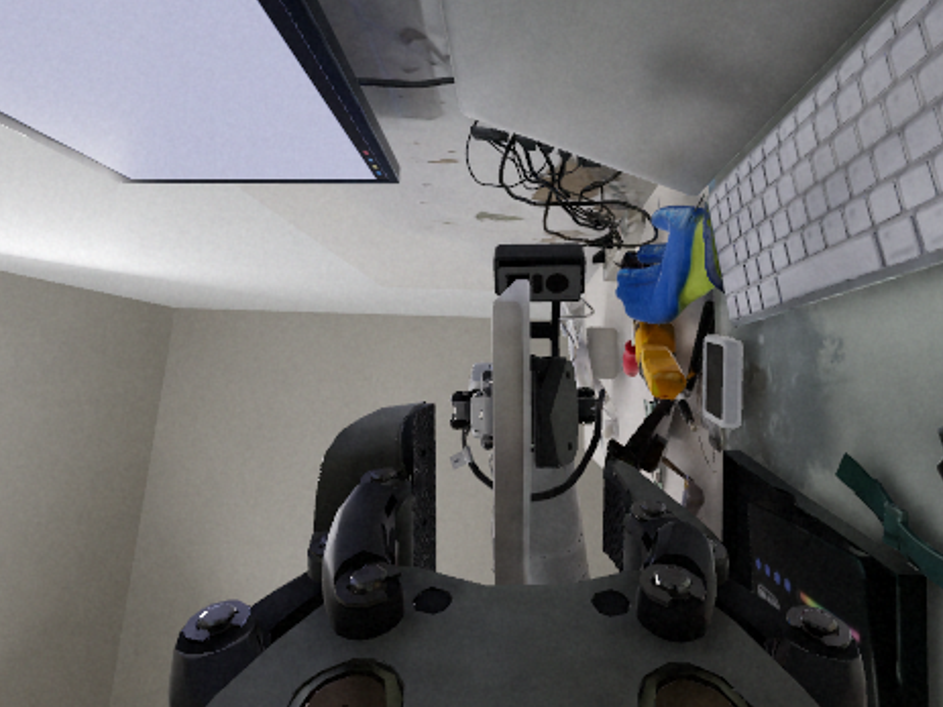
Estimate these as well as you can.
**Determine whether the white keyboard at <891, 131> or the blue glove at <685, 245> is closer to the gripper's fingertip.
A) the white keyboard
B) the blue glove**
A)

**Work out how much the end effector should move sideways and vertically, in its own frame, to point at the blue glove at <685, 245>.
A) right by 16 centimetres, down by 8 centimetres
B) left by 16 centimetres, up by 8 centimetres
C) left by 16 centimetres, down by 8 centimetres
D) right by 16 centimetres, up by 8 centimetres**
D)

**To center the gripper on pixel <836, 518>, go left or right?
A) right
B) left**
A)

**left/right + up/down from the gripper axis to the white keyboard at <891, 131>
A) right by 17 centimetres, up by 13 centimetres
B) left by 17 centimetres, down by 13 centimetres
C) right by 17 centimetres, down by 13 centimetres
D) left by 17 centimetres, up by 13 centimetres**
A)

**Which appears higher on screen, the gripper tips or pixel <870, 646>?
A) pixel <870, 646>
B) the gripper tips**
B)

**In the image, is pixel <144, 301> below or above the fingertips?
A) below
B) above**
B)

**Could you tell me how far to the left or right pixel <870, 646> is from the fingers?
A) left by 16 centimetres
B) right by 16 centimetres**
B)

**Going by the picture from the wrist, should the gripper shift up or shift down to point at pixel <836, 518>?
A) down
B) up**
A)

